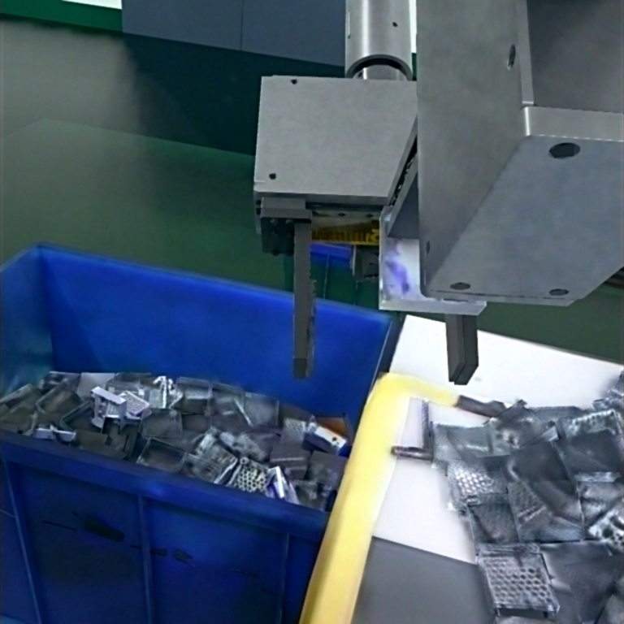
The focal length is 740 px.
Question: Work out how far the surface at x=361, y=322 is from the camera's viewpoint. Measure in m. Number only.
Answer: 0.921

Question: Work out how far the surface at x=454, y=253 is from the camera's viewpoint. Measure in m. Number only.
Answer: 0.175

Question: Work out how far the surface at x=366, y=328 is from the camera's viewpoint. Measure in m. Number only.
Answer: 0.924

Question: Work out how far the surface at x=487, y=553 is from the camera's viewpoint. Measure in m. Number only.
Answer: 0.491

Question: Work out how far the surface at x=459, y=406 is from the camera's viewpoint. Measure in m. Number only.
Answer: 0.640

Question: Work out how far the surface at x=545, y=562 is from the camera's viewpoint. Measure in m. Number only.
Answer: 0.502

